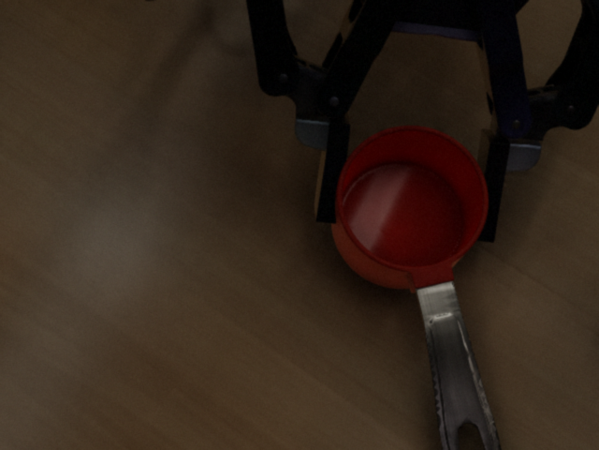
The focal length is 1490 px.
### Find the depth of the point at (479, 351). (Unit: millimetres) Use a full sentence.
From the lens, the point at (479, 351) is about 528 millimetres away.

### Tell me the distance from the viewpoint to the point at (65, 324). (Unit: millimetres) Answer in a sentence.
The distance between the camera and the point at (65, 324) comes out to 535 millimetres.

### depth from camera for the small red measuring cup at (412, 185)
(Unit: millimetres) Use a full sentence.
Seen from the camera, the small red measuring cup at (412, 185) lies at a depth of 549 millimetres.

### depth of the point at (244, 444)
(Unit: millimetres) Tell me briefly.
The camera depth at the point at (244, 444) is 510 millimetres.

### Tell me how far into the scene the point at (389, 293) sits, measured from the camera. (Unit: millimetres) Use a full sentence.
The distance between the lens and the point at (389, 293) is 540 millimetres.

### Camera distance of the point at (228, 363)? (Unit: millimetres) Use a full sentence.
From the lens, the point at (228, 363) is about 526 millimetres away.

### How much distance separates the camera from the point at (101, 404)? (Unit: millimetres) Use a full sentence.
The photo places the point at (101, 404) at a depth of 518 millimetres.

